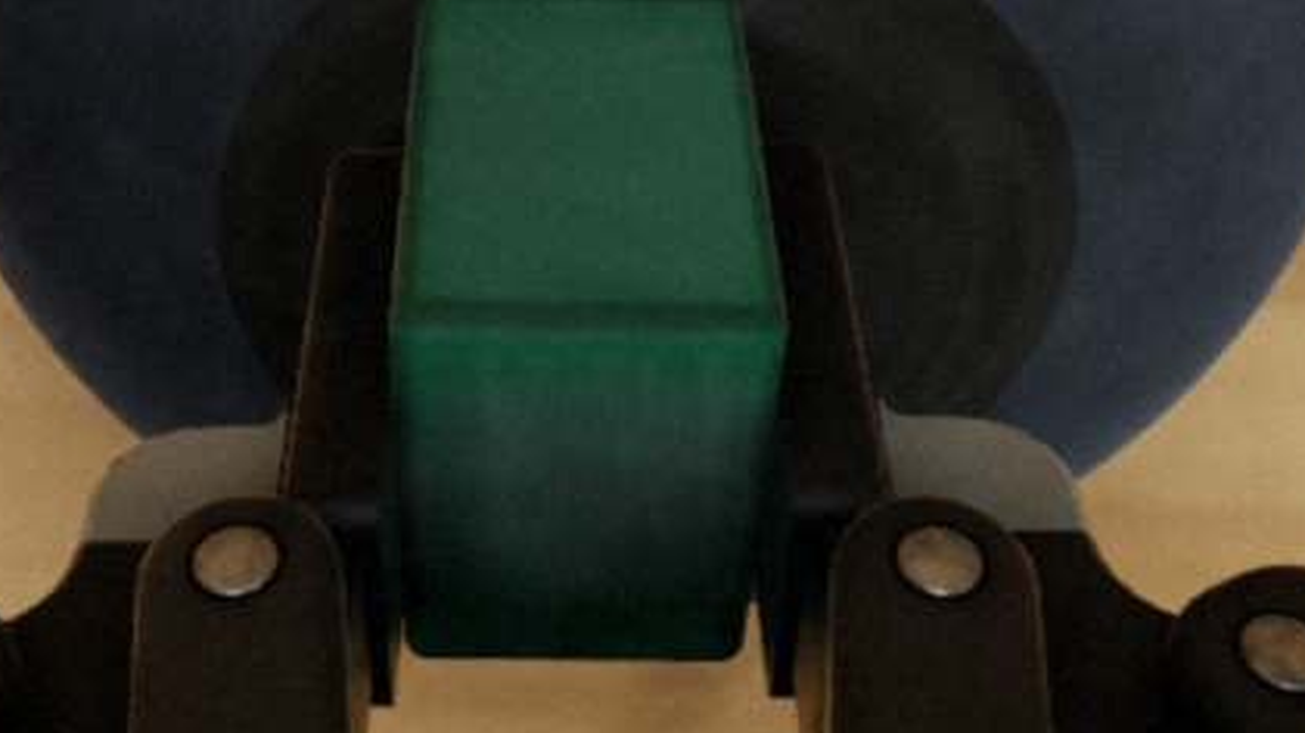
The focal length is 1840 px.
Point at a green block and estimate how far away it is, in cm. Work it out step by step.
Position in the image: (563, 470)
Endpoints: (389, 322), (785, 329)
Apparent span = √((785 − 389)² + (329 − 322)²) = 396 px
Physical span ≈ 2.5 cm
Distance from the camera = focal length × physical span / apparent span = 1840 × 2.5 / 396 = 11.6 cm
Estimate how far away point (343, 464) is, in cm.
11.7
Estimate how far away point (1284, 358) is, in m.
0.267
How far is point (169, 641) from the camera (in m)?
0.102
